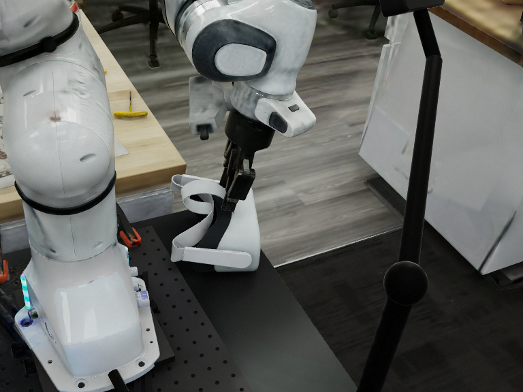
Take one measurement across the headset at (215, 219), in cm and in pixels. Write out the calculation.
Real size ≈ 15.0 cm
Opposite edges: (215, 180), (216, 271)
Apparent size = √((216 − 215)² + (271 − 180)²) = 91 px
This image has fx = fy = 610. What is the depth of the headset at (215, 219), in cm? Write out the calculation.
Depth = focal length × real size ÷ apparent size = 610 × 15.0 ÷ 91 = 100.5 cm
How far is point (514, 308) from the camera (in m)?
2.176
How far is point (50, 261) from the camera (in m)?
0.764
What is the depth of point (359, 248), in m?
2.352
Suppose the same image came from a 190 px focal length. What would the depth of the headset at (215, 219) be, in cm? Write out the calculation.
Depth = focal length × real size ÷ apparent size = 190 × 15.0 ÷ 91 = 31.3 cm
